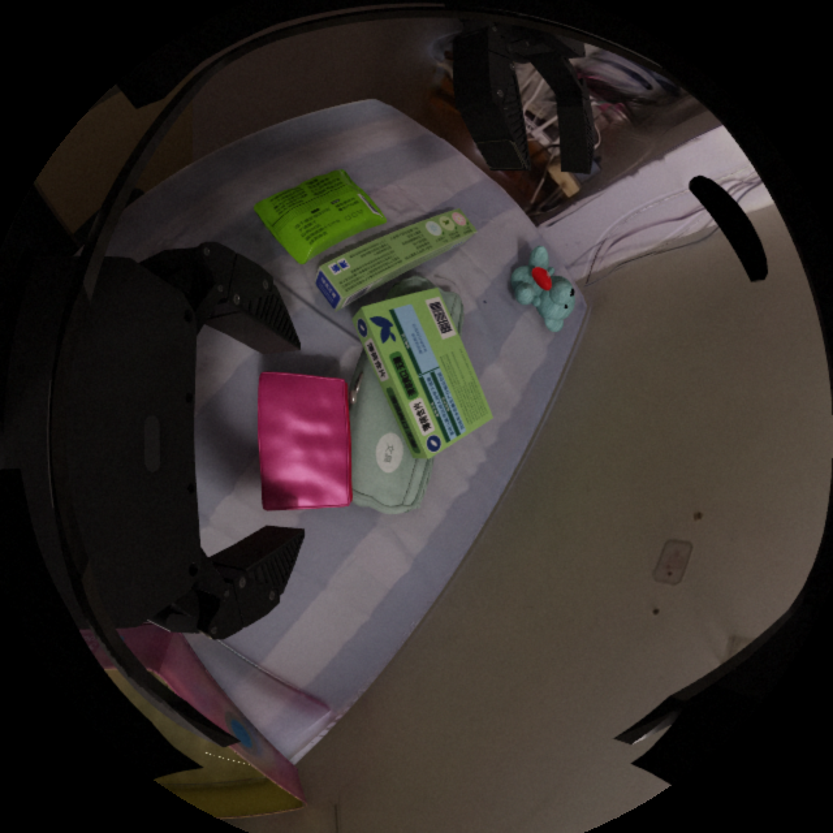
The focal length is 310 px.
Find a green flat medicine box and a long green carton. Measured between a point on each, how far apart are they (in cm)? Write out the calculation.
Green flat medicine box: pixel (428, 413), depth ≈ 23.2 cm
Long green carton: pixel (339, 288), depth ≈ 23.5 cm
Gap across the image ≈ 12.7 cm
Depth gap = 23.5 - 23.2 = 0.3 cm
Total distance = √(gap across the image² + depth gap²) = √(12.7² + 0.3²) = 12.7 cm
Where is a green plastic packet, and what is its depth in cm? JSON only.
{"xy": [300, 214], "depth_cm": 22.4}
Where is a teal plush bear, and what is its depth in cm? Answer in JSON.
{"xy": [542, 283], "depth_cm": 32.0}
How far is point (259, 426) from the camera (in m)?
0.192
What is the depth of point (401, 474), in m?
0.244
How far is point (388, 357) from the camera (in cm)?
22.0
